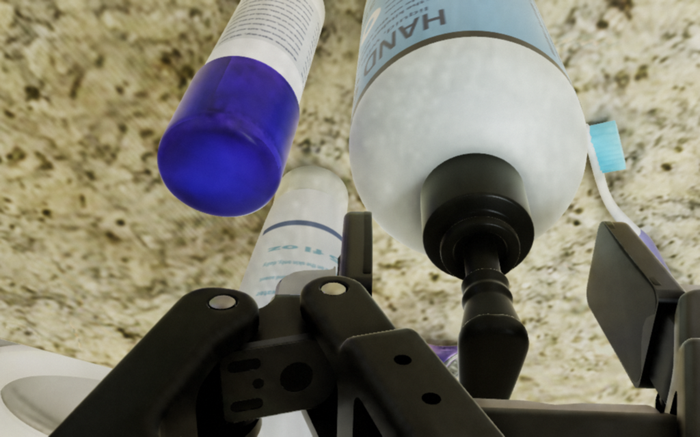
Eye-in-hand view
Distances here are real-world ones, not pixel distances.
[request] If I drew a straight line from the spot at (436, 142) to the spot at (433, 103), how long would it be? Roughly is fine. Write numbers in words.
[reply] One centimetre.
[request] Tell me how far into the scene the spot at (305, 432) sits, measured from the camera. Roughly is fine. Write numbers in words.
[reply] Twenty-two centimetres.
[request] distance from the spot at (158, 341) to the spot at (405, 330)? Roughly is fine. Write numbers in words.
[reply] Four centimetres.
